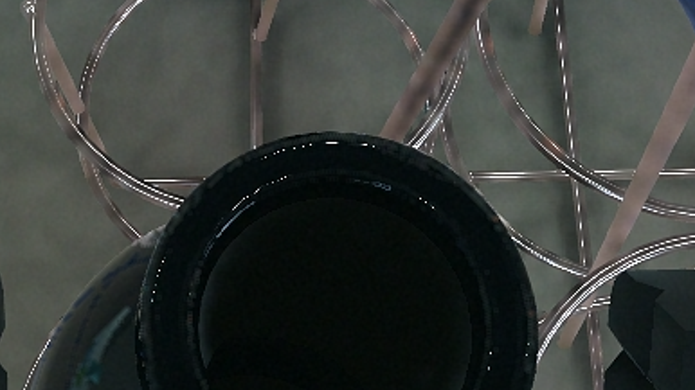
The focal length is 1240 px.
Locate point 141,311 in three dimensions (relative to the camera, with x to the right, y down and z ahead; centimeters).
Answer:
(-1.4, 0.8, 8.3)

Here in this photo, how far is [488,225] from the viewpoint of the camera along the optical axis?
0.281ft

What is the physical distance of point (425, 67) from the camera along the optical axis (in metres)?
0.16

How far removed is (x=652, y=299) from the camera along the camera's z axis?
0.353 feet

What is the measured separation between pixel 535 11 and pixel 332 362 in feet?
0.40

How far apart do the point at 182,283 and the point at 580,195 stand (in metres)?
0.28

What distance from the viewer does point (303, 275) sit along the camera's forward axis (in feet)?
0.38

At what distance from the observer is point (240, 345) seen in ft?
0.96

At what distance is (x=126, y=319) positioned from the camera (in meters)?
0.15

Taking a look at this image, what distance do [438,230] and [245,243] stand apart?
15 millimetres

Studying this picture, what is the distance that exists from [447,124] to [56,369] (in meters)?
0.15

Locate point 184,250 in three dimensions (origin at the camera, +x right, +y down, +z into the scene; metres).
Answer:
(-0.011, 0.004, 0.083)

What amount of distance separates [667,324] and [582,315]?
198 mm

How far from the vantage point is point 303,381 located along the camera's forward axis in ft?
1.04

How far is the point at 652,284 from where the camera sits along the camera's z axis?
0.11m

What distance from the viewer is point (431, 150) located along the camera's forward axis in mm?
295

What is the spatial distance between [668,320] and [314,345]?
0.602 feet

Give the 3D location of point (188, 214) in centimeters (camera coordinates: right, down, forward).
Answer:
(-1.1, 0.1, 8.4)
